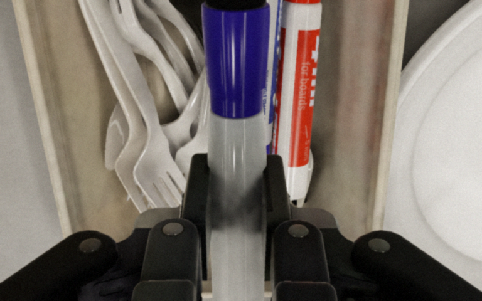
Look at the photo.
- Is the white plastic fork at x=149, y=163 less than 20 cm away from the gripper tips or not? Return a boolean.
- true
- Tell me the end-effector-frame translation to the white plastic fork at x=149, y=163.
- left: 4.5 cm, then down: 3.9 cm, then forward: 8.0 cm
